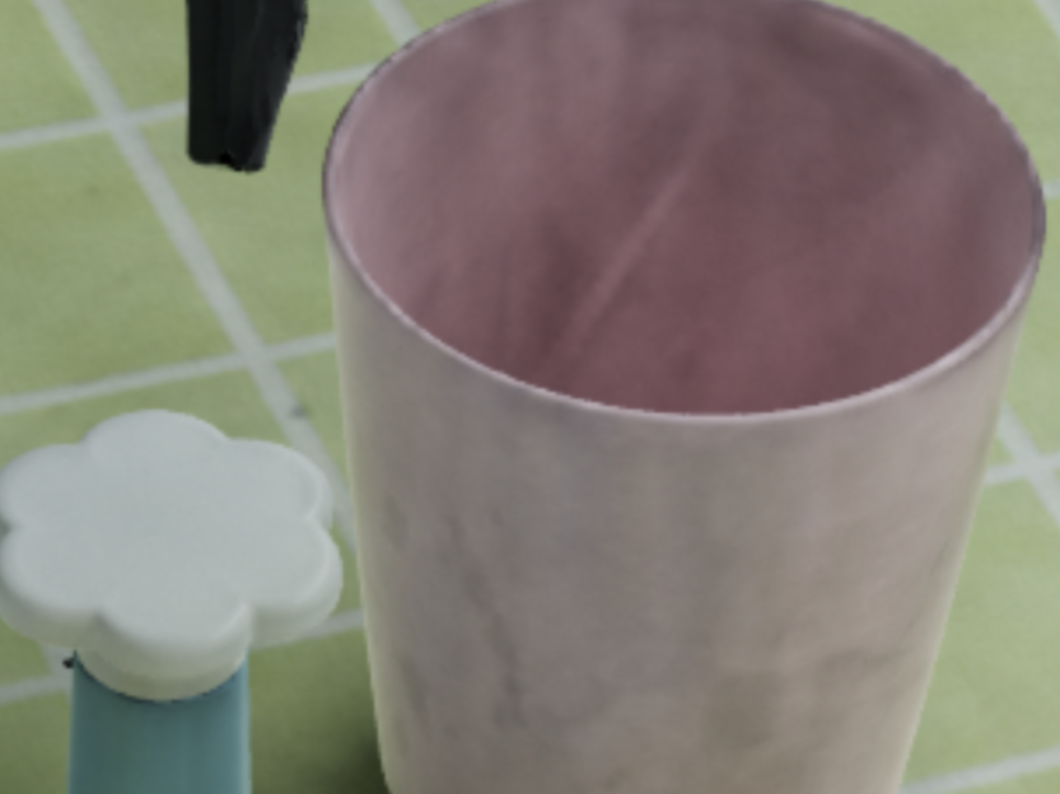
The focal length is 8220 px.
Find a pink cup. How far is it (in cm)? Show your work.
Pixel: (820, 306)
Opposite edges: (339, 374), (968, 532)
Size in pixels = √((968 - 339)² + (532 - 374)²) = 649 px
Actual size ≈ 6.8 cm
Distance from the camera = focal length · actual size / size in pixels = 8220 · 6.8 / 649 = 86.1 cm
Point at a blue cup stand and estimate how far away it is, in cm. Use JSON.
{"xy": [152, 634], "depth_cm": 71.5}
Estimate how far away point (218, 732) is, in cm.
73.5
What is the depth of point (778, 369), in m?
0.91
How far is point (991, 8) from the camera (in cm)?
102.6
